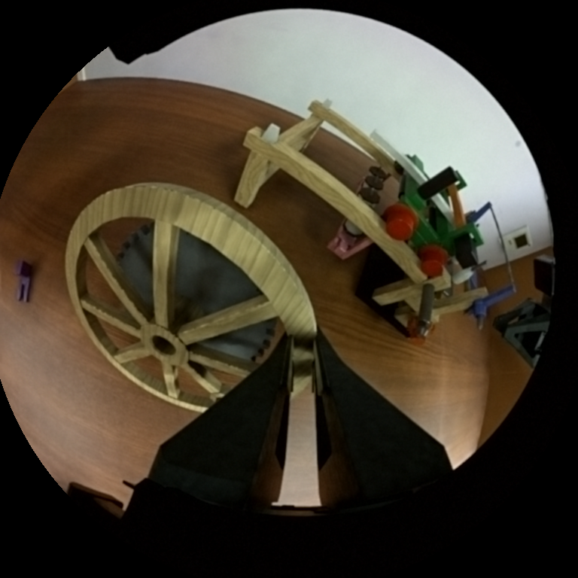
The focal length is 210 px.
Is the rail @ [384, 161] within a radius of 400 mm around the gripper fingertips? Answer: yes
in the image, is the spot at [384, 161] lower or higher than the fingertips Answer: higher
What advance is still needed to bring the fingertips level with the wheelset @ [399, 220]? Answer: about 88 mm
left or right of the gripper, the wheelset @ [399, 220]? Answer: right
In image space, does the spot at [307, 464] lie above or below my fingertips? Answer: below
